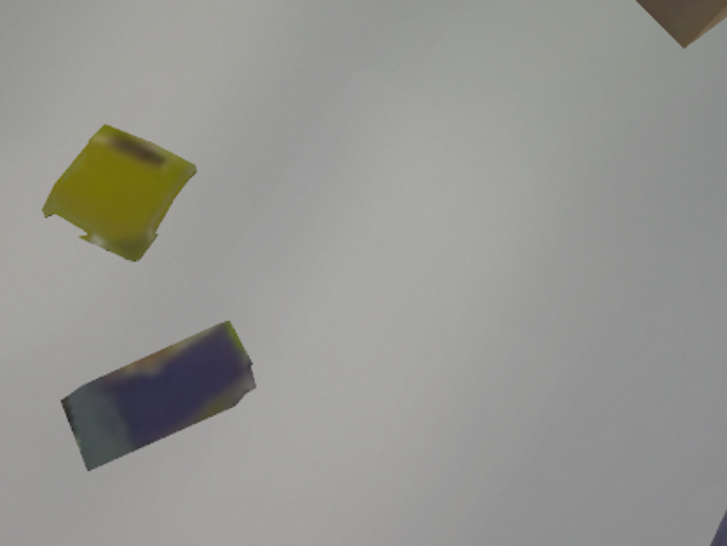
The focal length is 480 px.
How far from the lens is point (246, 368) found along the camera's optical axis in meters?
0.142

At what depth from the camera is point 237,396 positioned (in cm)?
13.9

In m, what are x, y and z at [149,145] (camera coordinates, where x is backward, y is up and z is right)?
(-0.159, 0.040, -0.072)

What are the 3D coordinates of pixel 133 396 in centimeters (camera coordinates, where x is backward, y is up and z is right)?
(-13.8, -3.8, -7.0)

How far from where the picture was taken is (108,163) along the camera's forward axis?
157mm

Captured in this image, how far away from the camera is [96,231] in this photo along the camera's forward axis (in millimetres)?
151

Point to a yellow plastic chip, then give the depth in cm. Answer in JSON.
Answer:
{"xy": [138, 197], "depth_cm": 15.4}

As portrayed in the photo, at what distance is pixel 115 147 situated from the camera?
159 mm

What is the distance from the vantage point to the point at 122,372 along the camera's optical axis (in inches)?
5.49

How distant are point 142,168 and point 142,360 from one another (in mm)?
63

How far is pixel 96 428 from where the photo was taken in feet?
0.442

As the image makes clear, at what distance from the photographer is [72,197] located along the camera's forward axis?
15.3 cm

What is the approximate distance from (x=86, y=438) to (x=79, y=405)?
0.033 ft

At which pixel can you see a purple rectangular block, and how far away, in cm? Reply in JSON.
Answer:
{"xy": [190, 363], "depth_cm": 14.1}
